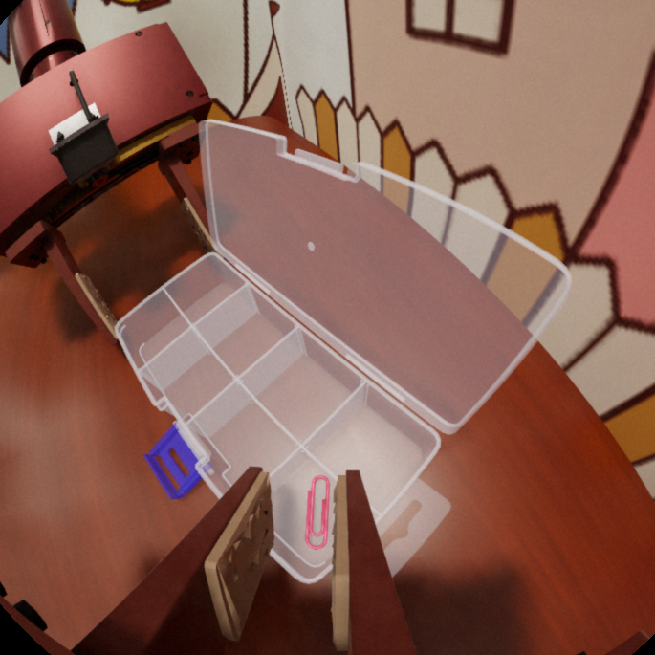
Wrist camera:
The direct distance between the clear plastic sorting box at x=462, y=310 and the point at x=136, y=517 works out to 14.4 cm.
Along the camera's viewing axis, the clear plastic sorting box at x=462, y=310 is 6.6 cm out.
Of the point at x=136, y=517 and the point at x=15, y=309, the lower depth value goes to the point at x=136, y=517.
